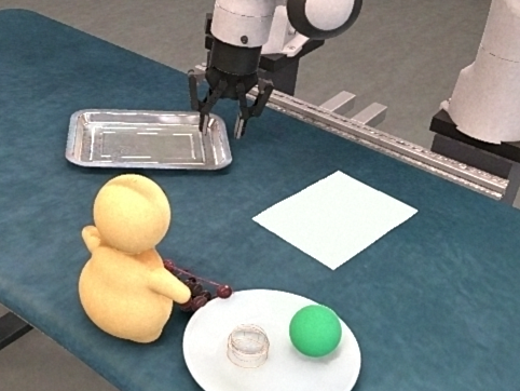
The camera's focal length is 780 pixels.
[request] what is distance of the small clear jar at 255,361 to the camera
I need it in centimeters. Answer in a sentence.
[reply] From the viewpoint of this photo, the small clear jar at 255,361 is 88cm away.
[request] How broad is the green ball at 313,339, in centimeters? Answer in a sentence.
[reply] Side to side, the width of the green ball at 313,339 is about 6cm.
[request] Depth-wise, which is further back, the yellow plush toy at 122,285 or the white rectangular sheet at 367,207? Answer in a sentence.
[reply] Measured from the camera, the farther of the yellow plush toy at 122,285 and the white rectangular sheet at 367,207 is the white rectangular sheet.
[request] What's the range from the camera to the metal tray at 149,133, in centimeters? Answer in a sentence.
[reply] From where the picture was taken, the metal tray at 149,133 is about 131cm away.
[request] What depth does the camera see the green ball at 313,339 at, in centimeters? Tell me briefly.
[reply] The scene depth at the green ball at 313,339 is 87cm.
